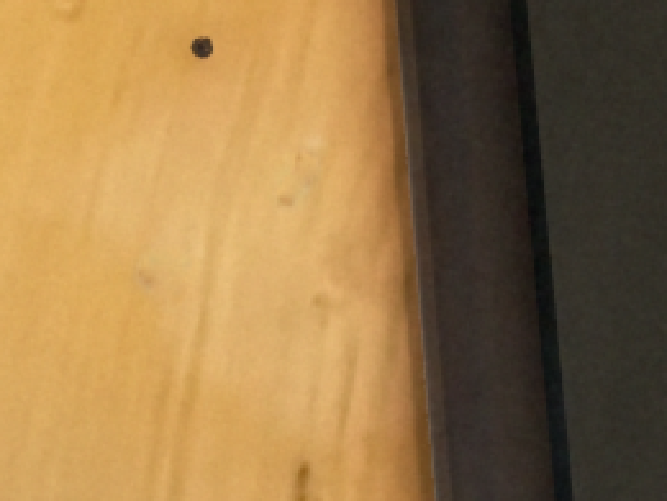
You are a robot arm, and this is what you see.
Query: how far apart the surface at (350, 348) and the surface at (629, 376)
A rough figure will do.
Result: Approximately 0.05 meters.
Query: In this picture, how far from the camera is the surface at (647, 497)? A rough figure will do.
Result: It's 0.17 meters away.
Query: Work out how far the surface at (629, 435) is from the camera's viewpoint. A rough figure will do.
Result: Close to 0.17 meters.
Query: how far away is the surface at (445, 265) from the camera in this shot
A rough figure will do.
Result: Close to 0.17 meters.
